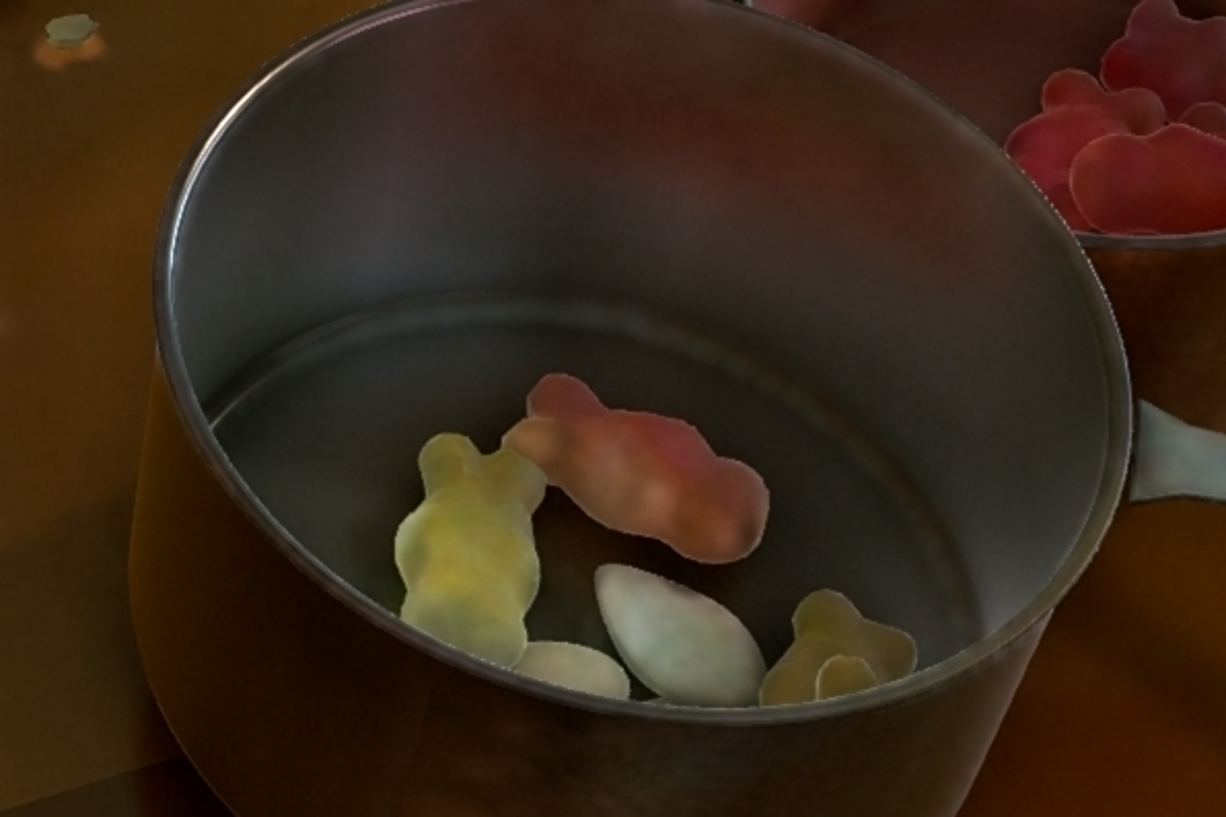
Question: The length of the red jelly sweet at pixel [723, 521] is what in inches?
Answer: Approximately 1.0in.

Question: Estimate the distance between the camera and the yellow jelly sweet at pixel [467, 536]. Report lengths in inches.
Answer: Approximately 17.1in.

